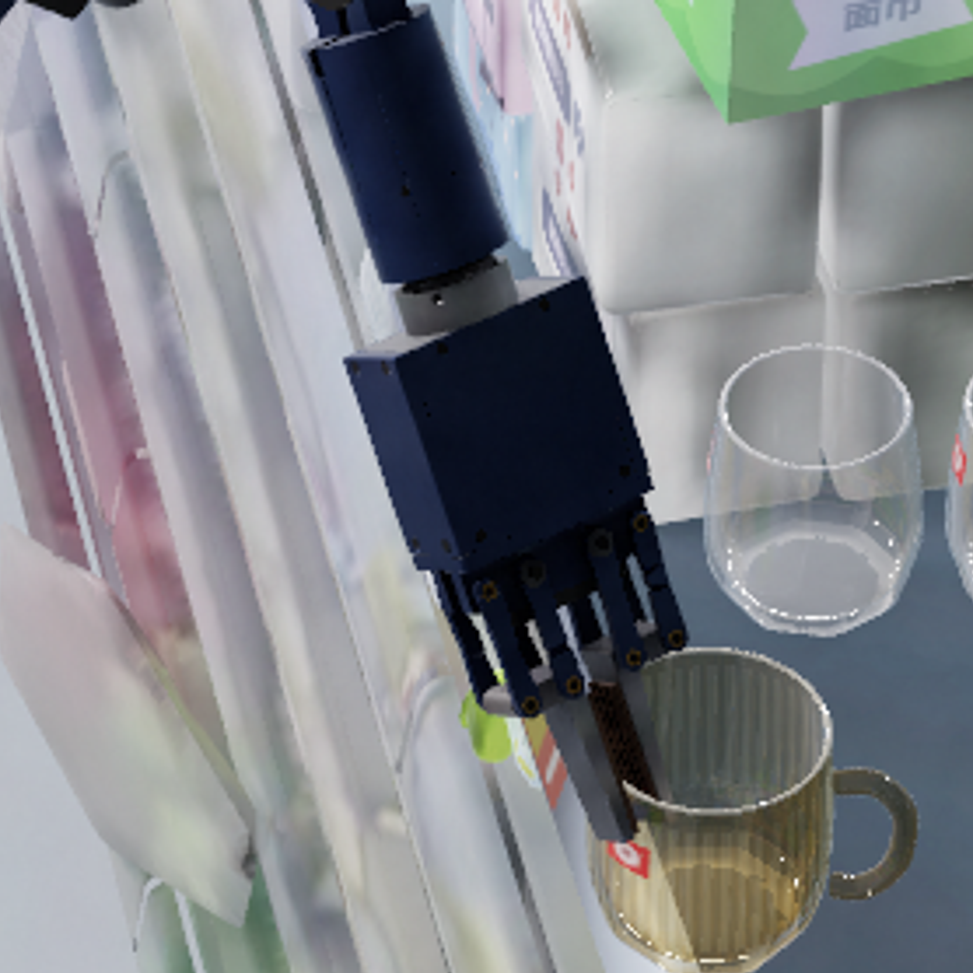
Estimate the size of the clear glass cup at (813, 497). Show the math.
True size ≈ 11.2 cm
Edge pixels: (813, 347), (813, 633)
Size in the image = 633 − 347 = 286 px
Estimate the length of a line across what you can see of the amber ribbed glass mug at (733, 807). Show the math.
True size ≈ 10.9 cm
Edge pixels: (609, 923), (828, 720)
Size in the image = √((828 − 609)² + (923 − 720)²) = 299 px
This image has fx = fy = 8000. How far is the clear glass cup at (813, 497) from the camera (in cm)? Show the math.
Depth = focal length × true size ÷ size in the image = 8000 × 11.2 ÷ 286 = 313.3 cm
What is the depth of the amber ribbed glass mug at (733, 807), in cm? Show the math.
Depth = focal length × true size ÷ size in the image = 8000 × 10.9 ÷ 299 = 291.6 cm
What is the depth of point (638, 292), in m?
3.098
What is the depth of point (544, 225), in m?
3.256
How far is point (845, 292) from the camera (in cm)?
311.9
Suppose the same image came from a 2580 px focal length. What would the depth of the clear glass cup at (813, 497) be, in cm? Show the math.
Depth = focal length × true size ÷ size in the image = 2580 × 11.2 ÷ 286 = 101.0 cm
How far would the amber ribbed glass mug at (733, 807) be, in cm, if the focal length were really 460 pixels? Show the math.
Depth = focal length × true size ÷ size in the image = 460 × 10.9 ÷ 299 = 16.8 cm
